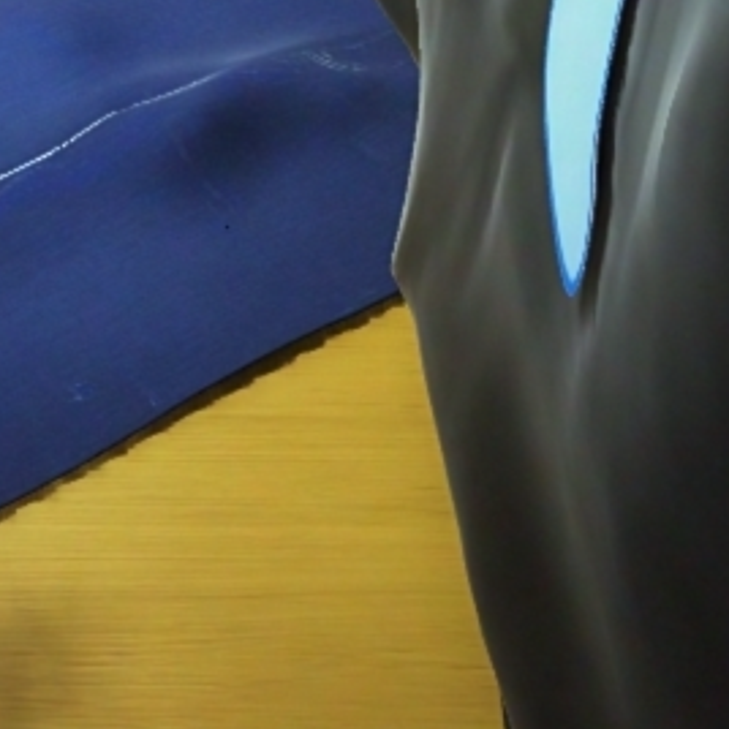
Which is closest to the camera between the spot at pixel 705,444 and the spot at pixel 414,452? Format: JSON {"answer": "spot at pixel 705,444"}
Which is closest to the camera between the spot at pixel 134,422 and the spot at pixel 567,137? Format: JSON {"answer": "spot at pixel 567,137"}
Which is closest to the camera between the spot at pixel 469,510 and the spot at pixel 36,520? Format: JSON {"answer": "spot at pixel 469,510"}
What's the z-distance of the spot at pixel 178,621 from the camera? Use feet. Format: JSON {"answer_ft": 4.2}
